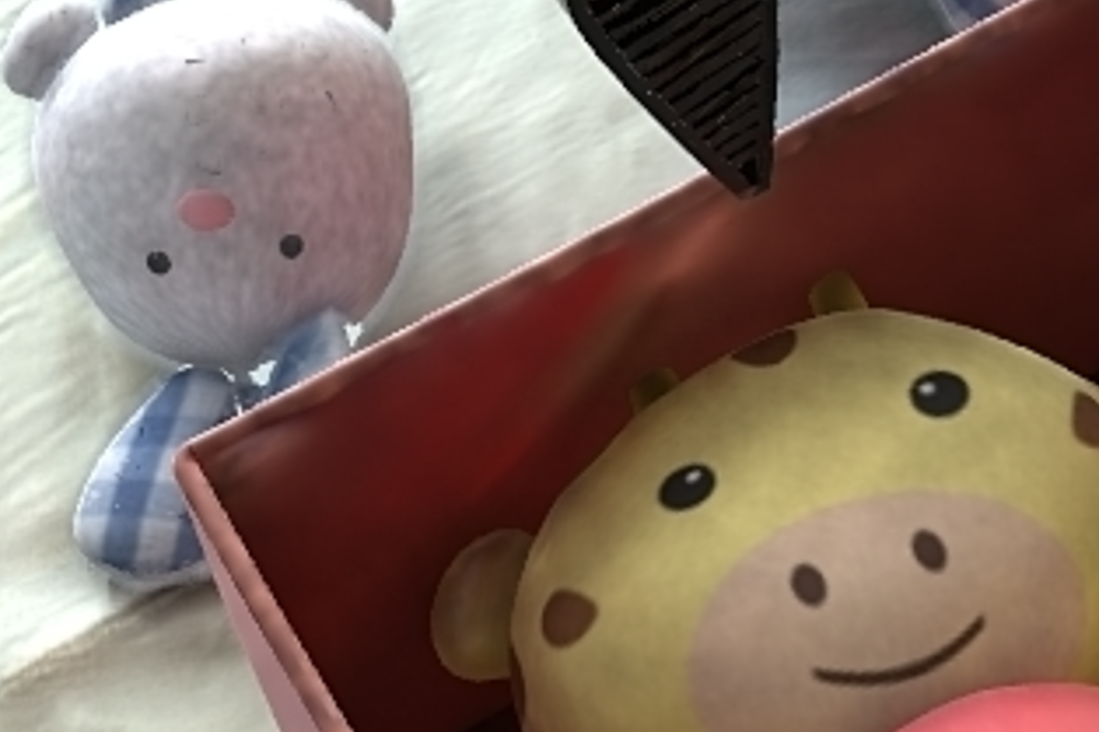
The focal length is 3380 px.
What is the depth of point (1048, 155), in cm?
61.6
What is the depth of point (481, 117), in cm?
73.5
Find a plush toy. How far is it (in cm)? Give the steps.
Position in the image: (218, 36)
Endpoints: (42, 248), (426, 179)
Span in pixels = √((426 − 42)² + (248 − 179)²) = 390 px
Physical span ≈ 7.8 cm
Depth = focal length × physical span / span in pixels = 3380 × 7.8 / 390 = 67.6 cm
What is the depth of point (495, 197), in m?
0.721
